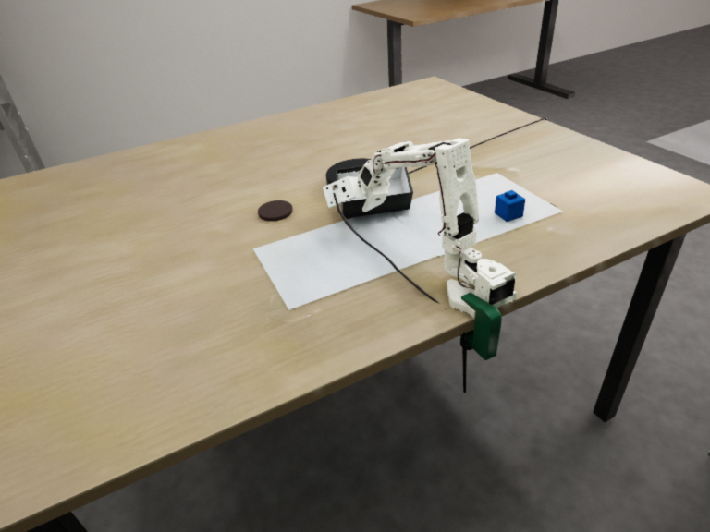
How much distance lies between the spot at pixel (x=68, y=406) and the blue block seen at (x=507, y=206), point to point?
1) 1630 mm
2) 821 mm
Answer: 2
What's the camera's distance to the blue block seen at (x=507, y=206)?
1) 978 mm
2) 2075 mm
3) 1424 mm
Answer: 1
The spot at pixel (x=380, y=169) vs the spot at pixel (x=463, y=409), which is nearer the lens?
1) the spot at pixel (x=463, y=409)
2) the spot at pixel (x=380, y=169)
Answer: 2
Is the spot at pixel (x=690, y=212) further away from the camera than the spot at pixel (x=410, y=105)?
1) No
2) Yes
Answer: 1
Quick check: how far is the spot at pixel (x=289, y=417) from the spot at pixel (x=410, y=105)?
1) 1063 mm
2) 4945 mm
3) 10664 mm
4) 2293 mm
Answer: 1
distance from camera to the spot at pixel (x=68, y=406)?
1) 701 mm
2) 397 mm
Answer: 1
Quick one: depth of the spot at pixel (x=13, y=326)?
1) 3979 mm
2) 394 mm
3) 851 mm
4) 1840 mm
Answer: 3
